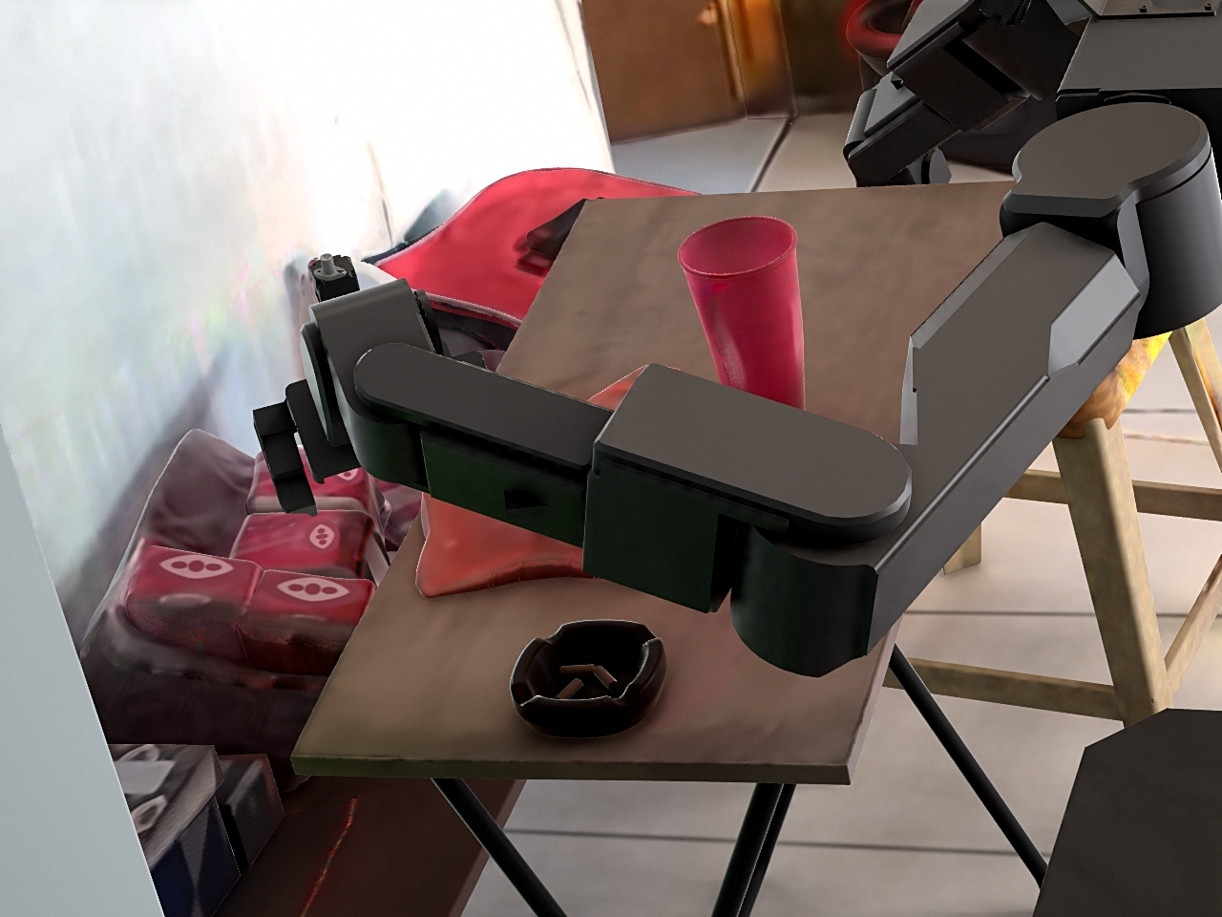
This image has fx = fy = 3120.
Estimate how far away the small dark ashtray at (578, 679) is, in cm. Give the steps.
Real span ~ 10.4 cm
Endpoints: (510, 679), (665, 679)
Span in the image = 665 - 510 = 155 px
Distance from the camera = focal length * real span / span in the image = 3120 * 10.4 / 155 = 209.3 cm
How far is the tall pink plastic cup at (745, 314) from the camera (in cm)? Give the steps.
Real span ~ 7.5 cm
Endpoints: (699, 318), (801, 311)
Span in the image = sqrt((801 - 699)**2 + (318 - 311)**2) = 102 px
Distance from the camera = focal length * real span / span in the image = 3120 * 7.5 / 102 = 229.4 cm
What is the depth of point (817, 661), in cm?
167.7
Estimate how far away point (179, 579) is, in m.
2.544
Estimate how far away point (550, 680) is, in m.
2.118
